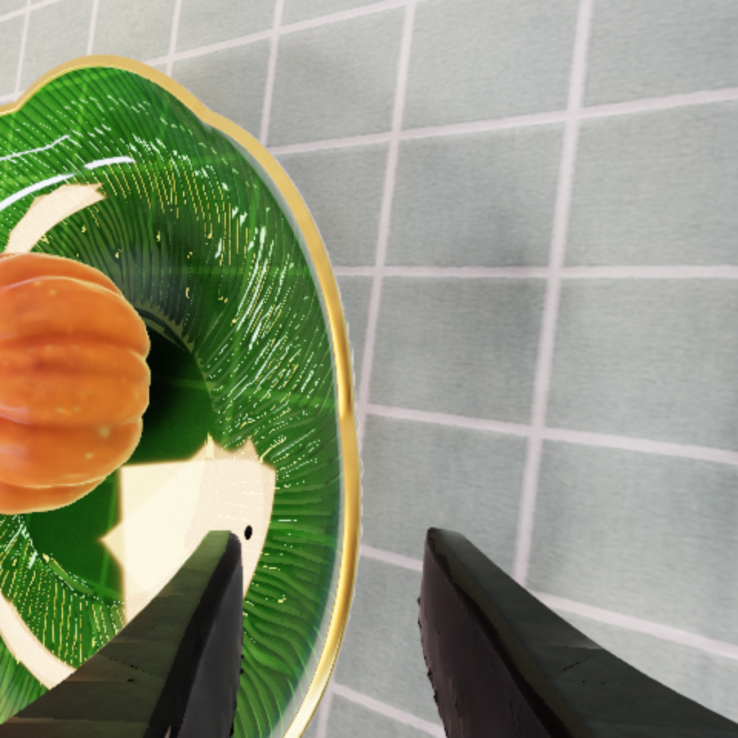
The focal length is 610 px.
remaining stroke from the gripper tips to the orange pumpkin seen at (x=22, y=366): 69 mm
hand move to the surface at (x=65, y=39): left by 105 mm, up by 125 mm and forward by 199 mm
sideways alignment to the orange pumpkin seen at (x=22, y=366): left by 82 mm
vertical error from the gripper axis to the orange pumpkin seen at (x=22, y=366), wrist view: up by 18 mm
